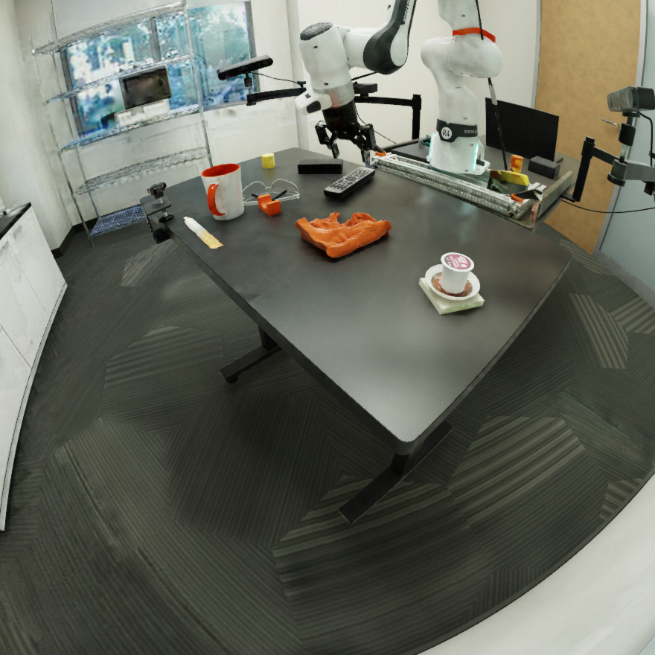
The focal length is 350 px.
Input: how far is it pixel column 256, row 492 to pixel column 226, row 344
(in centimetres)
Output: Approx. 75.3 cm
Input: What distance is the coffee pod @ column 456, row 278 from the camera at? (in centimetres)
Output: Approx. 47.6 cm
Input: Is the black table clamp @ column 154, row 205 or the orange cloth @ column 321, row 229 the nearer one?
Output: The orange cloth
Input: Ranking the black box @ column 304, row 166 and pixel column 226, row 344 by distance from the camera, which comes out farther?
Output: Pixel column 226, row 344
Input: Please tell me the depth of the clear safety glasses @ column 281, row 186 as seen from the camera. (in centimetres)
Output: Approx. 82.1 cm
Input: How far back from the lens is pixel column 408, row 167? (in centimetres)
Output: Approx. 96.2 cm
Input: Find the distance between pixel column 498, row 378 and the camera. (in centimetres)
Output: Approx. 140.3 cm
